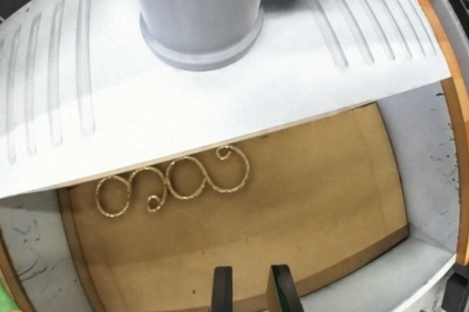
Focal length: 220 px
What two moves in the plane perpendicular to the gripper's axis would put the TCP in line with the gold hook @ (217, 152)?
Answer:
It's 1.8 centimetres to the left and 3.2 centimetres up in the gripper's frame.
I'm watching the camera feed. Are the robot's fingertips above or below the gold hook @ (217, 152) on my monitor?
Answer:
The robot's fingertips appear below the gold hook @ (217, 152) in the 2D image.
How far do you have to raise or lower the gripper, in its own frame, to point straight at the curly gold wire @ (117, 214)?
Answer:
In the end effector's frame, the vertical correction needed to align with the curly gold wire @ (117, 214) is 2.0 centimetres down.
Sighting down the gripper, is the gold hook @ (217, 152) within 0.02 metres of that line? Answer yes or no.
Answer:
No.
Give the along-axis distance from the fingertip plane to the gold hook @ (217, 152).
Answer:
Roughly 10.3 centimetres.
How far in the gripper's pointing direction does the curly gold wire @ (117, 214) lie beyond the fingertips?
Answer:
Looks like 8.0 centimetres.
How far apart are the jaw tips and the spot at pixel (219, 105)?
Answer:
Something like 7.4 centimetres.
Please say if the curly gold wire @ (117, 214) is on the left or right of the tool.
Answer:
Left, I think.
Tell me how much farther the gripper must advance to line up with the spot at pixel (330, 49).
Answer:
Around 2.5 centimetres to go.
